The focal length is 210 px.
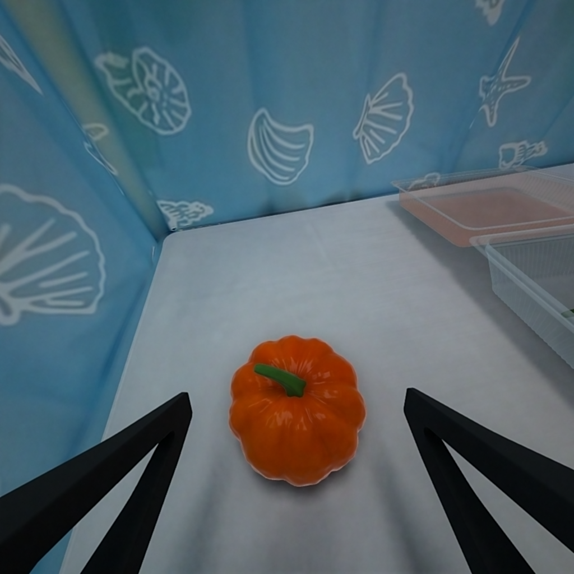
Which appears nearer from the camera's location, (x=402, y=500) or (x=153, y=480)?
(x=153, y=480)

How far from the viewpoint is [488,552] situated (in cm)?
6.2

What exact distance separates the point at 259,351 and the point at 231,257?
0.194 meters

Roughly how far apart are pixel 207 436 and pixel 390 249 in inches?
11.49

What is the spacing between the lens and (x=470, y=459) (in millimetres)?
63

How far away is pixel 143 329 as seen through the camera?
23.5 centimetres

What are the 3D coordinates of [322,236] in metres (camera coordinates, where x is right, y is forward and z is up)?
(0.054, 0.329, 0.078)

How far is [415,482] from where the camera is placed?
13.5 cm

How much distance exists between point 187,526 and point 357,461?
113 mm

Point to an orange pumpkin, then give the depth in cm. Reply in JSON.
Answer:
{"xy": [317, 412], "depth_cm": 11.8}

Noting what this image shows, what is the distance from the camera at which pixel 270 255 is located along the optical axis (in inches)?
12.08

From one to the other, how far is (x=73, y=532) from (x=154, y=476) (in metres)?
0.131

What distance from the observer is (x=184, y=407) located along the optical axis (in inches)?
3.72

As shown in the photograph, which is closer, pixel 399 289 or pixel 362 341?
pixel 362 341

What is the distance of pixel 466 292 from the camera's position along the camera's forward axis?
234mm

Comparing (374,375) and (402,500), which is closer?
(402,500)

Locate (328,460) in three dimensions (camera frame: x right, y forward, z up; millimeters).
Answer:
(22, 113, -91)

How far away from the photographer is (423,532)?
0.121 m
